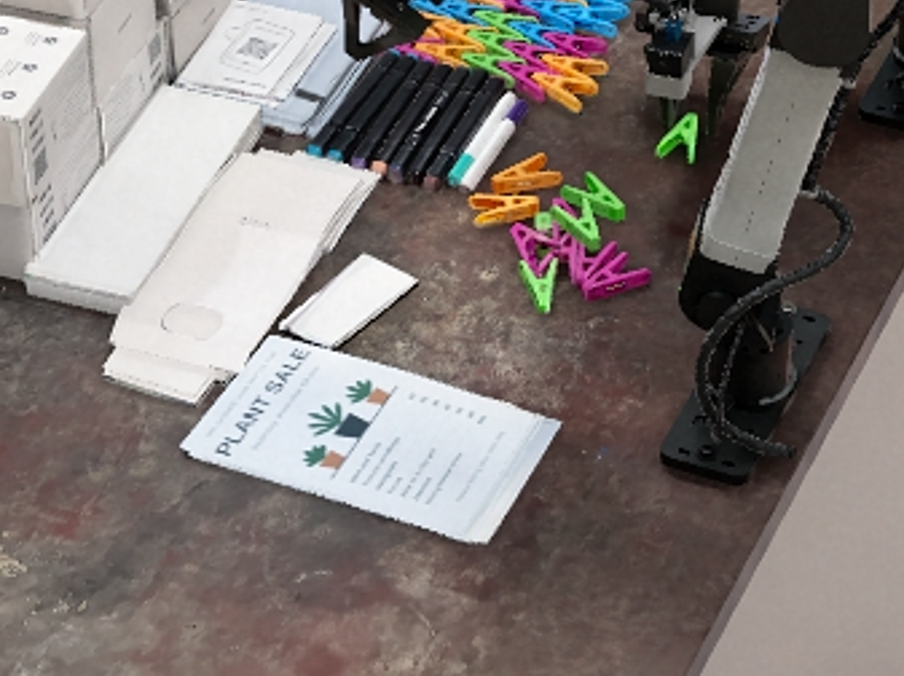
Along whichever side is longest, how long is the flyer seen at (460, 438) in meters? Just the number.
0.22
